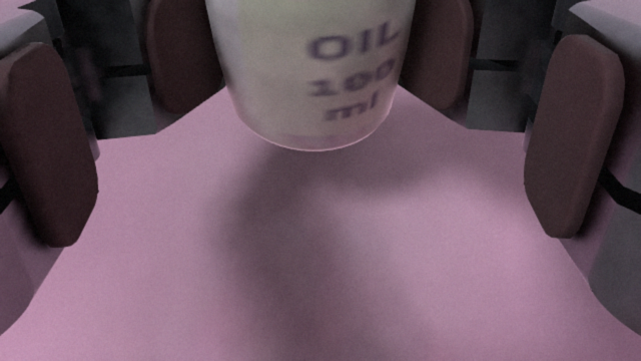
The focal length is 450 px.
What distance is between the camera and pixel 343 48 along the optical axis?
0.347 feet

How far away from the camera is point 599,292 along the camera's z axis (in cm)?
6.4

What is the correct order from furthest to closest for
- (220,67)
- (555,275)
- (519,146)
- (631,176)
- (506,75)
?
(519,146), (555,275), (220,67), (506,75), (631,176)

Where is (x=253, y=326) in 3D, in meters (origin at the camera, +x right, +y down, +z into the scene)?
(-0.023, 0.051, 0.158)

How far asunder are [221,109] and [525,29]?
0.141 metres

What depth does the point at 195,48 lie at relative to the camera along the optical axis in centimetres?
12.0

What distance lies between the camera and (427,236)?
178 millimetres

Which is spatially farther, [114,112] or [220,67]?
[220,67]

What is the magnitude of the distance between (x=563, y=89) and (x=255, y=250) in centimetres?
12.7

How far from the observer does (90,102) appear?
0.104 m

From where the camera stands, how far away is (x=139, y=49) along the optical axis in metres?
0.103

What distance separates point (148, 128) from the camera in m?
0.113

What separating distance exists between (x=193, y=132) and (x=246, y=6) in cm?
11.0

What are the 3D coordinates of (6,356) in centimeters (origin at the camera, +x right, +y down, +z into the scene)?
(-10.4, 5.8, 15.1)

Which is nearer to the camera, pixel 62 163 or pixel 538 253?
pixel 62 163

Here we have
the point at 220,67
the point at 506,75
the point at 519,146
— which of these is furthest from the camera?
the point at 519,146

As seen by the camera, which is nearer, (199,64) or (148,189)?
(199,64)

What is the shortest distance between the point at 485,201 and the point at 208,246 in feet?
0.369

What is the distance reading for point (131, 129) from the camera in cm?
11.2

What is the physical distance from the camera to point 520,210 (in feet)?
0.607

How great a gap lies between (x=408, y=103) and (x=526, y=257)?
0.279 ft

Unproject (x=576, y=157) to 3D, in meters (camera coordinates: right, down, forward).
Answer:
(0.036, -0.003, 0.065)

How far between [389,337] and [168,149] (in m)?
0.118
